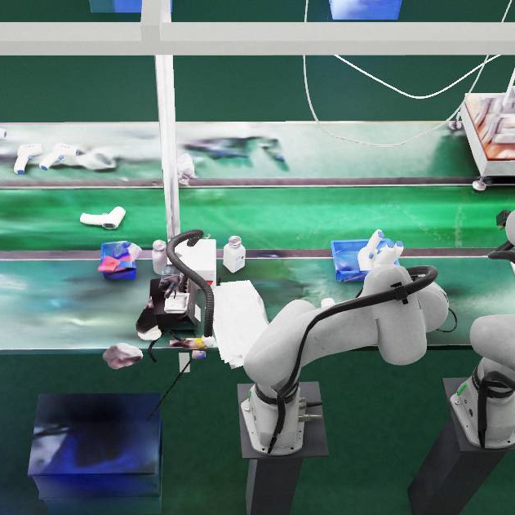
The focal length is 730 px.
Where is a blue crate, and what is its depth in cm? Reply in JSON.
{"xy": [76, 446], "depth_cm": 240.7}
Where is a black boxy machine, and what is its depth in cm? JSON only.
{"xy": [172, 296], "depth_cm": 221.2}
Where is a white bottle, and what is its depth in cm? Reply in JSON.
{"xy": [232, 257], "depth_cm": 233.7}
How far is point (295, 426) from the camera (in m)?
2.000
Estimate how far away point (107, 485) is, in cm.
244.4
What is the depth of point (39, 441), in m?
2.418
